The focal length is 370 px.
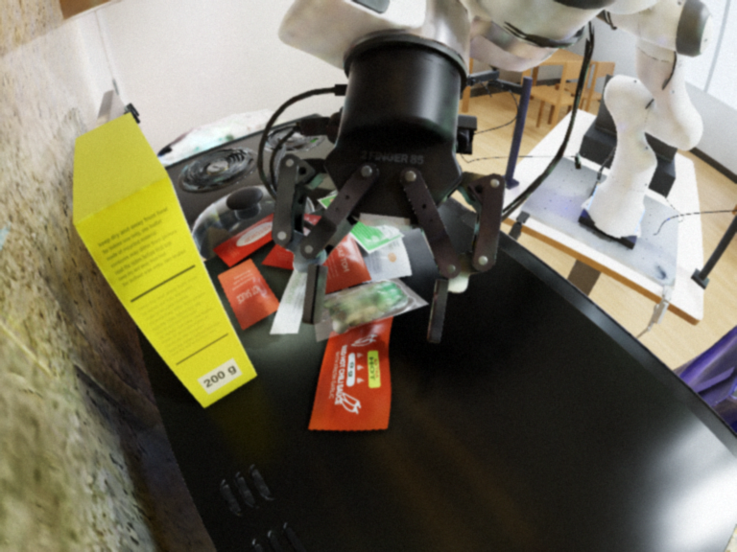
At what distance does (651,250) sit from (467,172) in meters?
0.921

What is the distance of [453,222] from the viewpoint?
1.141 feet

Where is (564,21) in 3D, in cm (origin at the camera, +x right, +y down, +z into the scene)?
(13.6, -17.7, 18.9)

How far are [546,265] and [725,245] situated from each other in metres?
0.806

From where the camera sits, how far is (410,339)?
25.7 cm

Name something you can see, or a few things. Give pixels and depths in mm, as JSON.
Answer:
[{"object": "red chili sachet", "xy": [367, 404], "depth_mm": 218}, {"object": "ketchup sachet", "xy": [248, 244], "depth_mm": 326}]

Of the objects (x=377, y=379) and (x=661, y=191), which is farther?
(x=661, y=191)

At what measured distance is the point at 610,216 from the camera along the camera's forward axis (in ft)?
2.589

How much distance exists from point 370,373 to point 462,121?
210 mm

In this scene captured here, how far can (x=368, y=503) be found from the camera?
0.180 m

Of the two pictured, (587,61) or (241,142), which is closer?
(587,61)

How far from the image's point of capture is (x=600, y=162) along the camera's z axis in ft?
3.704

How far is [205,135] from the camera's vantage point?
102.8cm

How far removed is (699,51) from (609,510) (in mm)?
602

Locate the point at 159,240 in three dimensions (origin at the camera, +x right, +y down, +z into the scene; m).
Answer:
(-0.089, -0.015, 0.140)

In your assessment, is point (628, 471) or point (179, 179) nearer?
point (628, 471)

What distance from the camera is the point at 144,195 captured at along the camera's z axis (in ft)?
0.409

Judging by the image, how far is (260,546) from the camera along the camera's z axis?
0.160m
